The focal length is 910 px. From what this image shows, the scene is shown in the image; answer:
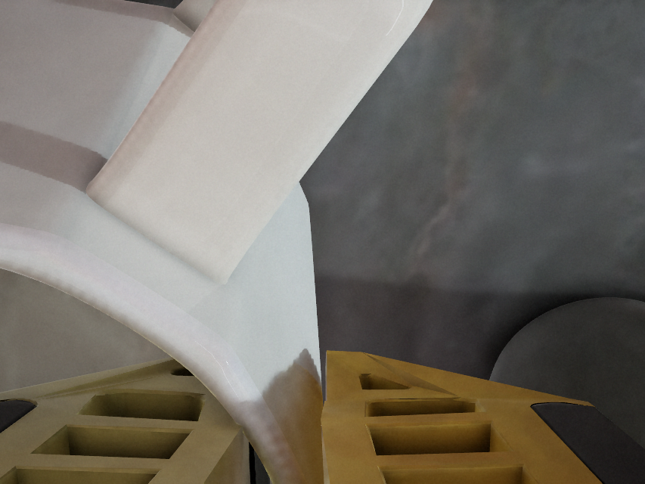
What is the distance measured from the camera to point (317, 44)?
75mm

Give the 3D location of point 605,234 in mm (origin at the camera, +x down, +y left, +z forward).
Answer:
(-2, -67, 213)

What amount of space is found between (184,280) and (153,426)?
1.3cm

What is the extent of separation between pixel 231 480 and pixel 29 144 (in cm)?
3.7

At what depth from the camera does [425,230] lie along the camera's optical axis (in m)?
0.21

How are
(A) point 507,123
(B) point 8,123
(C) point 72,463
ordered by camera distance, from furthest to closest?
(A) point 507,123 → (B) point 8,123 → (C) point 72,463

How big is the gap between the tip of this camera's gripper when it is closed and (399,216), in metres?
0.10

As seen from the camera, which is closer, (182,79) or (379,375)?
(182,79)

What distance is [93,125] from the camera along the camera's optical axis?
93 mm

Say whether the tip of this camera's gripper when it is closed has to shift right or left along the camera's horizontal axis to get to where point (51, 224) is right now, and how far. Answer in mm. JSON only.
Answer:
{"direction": "left", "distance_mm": 19}

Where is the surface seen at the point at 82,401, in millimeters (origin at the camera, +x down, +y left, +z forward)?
(15, 23, 87)

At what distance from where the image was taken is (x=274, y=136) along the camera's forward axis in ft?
0.26

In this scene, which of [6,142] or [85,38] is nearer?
[6,142]

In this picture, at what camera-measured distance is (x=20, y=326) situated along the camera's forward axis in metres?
0.18

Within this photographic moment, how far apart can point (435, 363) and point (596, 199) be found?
5.9 cm

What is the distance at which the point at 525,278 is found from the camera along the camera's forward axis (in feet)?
0.72

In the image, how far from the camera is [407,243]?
0.706 feet

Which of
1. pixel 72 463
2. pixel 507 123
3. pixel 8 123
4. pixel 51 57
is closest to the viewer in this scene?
pixel 72 463

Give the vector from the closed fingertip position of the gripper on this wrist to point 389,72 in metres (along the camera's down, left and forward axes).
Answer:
(-0.057, -0.018, 0.079)

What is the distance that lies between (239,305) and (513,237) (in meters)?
0.14

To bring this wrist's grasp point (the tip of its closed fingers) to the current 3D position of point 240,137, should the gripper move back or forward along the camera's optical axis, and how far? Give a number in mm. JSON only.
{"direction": "back", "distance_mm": 38}

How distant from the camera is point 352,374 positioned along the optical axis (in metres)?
0.10

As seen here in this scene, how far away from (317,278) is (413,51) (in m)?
0.06

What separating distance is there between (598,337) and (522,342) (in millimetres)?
23

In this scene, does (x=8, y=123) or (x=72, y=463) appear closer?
(x=72, y=463)

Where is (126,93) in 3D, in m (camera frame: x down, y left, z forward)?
(-0.017, 0.022, 0.104)

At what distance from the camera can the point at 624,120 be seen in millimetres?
199
